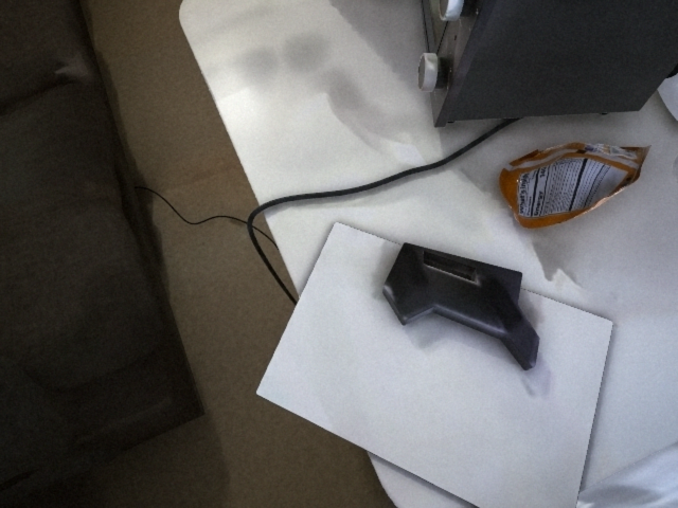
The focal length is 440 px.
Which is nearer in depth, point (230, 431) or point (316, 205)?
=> point (316, 205)
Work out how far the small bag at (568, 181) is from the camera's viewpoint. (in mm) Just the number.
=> 433
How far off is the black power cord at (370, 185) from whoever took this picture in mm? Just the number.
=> 493
